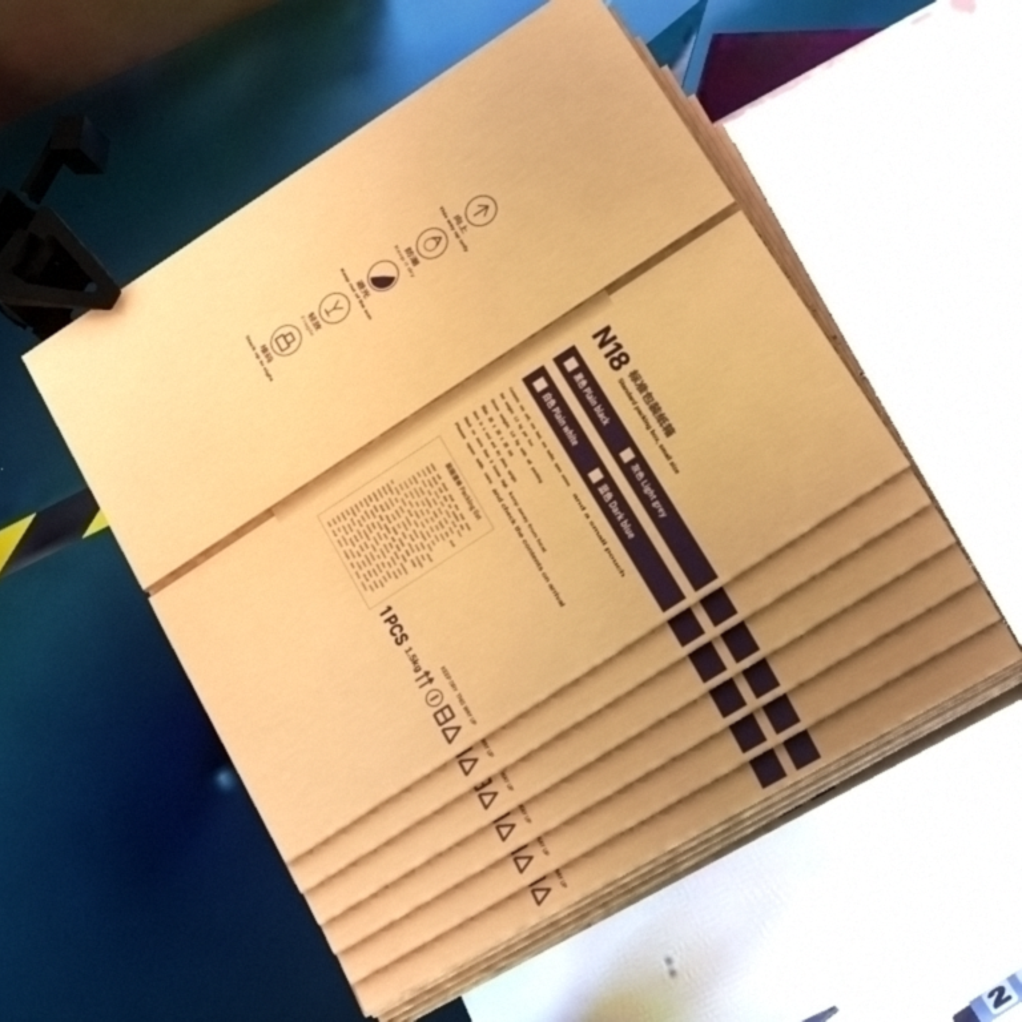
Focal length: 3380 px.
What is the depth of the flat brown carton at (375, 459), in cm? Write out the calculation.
Actual size ≈ 44.0 cm
Endpoints: (150, 604), (748, 221)
Apparent size = √((748 − 150)² + (604 − 221)²) = 710 px
Depth = focal length × actual size ÷ apparent size = 3380 × 44.0 ÷ 710 = 209.5 cm
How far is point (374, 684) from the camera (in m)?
2.044
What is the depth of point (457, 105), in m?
2.153
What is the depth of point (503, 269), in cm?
210.4
